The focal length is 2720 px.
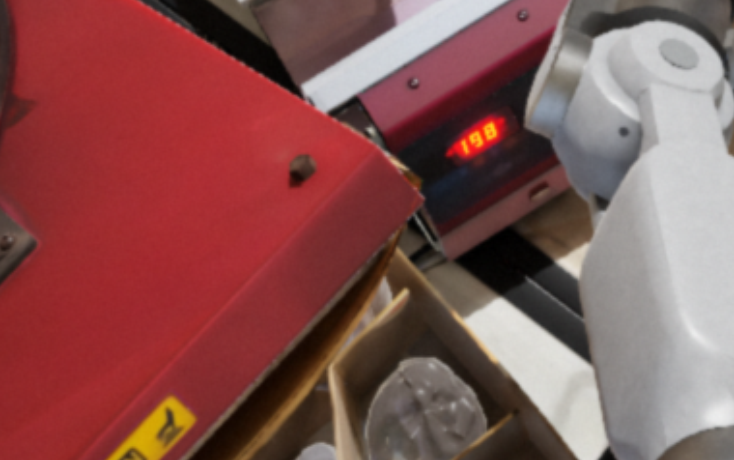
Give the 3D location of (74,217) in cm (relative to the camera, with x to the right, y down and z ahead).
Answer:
(-14.9, -0.6, 139.7)

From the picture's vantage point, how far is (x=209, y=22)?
1.911 m

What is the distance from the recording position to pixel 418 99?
171.9 centimetres

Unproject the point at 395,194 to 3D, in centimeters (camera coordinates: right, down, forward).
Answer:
(1.3, -1.7, 128.7)

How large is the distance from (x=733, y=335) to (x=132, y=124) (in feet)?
1.152

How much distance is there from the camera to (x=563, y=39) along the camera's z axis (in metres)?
1.418

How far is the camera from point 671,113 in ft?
4.505

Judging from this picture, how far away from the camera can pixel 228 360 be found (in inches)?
50.11

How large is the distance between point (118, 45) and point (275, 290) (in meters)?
0.268

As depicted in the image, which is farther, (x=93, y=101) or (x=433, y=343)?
(x=433, y=343)

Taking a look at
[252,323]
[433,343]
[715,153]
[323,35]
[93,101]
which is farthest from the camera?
[323,35]

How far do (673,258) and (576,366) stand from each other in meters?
0.537

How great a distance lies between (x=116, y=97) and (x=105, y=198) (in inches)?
3.22

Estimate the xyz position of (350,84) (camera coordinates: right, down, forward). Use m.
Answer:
(-0.010, -0.092, 1.727)

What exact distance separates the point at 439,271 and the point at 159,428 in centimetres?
60.1

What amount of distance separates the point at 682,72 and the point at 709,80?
0.051 feet

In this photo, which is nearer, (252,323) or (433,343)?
(252,323)

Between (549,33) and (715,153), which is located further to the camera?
(549,33)

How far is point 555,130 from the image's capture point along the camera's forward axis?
1424 mm

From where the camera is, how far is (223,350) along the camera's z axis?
1270 mm

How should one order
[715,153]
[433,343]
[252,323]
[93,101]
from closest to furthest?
[252,323]
[715,153]
[93,101]
[433,343]

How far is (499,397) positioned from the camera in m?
1.665

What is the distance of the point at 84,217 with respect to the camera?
1391mm
